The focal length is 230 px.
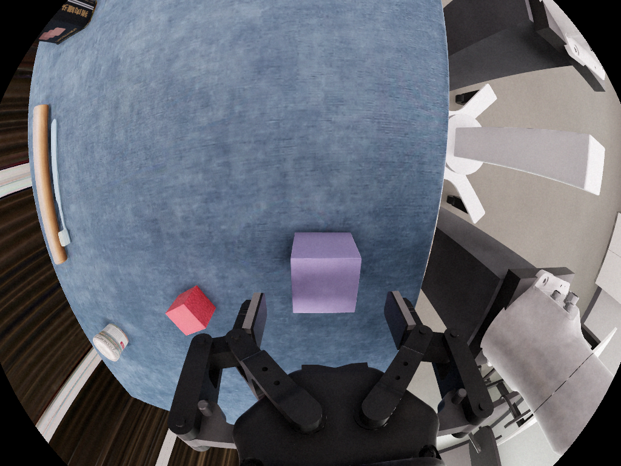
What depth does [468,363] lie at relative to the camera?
0.272ft

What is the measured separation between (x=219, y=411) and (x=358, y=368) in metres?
0.066

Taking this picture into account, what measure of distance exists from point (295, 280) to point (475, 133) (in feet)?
1.742

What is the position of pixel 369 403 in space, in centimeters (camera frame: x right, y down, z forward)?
(2.2, 6.3, 6.7)

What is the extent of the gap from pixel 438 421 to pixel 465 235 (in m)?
0.419

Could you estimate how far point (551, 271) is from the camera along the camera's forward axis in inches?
8.59

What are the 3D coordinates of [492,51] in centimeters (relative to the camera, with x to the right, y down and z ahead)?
(32.1, -31.9, 22.6)

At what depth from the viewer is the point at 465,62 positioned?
1.013 feet

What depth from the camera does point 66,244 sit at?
0.197m

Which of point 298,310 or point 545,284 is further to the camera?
point 545,284

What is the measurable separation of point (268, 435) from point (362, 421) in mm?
35

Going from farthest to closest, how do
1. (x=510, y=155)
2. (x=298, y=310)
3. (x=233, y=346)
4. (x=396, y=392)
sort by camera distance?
(x=510, y=155) > (x=298, y=310) > (x=233, y=346) > (x=396, y=392)

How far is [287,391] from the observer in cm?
7.5

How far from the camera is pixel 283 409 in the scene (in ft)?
0.216

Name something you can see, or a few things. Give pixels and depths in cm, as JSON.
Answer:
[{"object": "purple cube", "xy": [314, 260], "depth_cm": 15.9}, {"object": "red cube", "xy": [186, 316], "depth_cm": 20.1}, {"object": "white toothbrush", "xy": [63, 233], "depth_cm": 19.3}, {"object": "white jar", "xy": [120, 337], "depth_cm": 25.9}]

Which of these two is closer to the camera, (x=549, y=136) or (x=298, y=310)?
(x=298, y=310)

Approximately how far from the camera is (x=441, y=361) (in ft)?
0.345

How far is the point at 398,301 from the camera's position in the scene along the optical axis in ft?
0.450
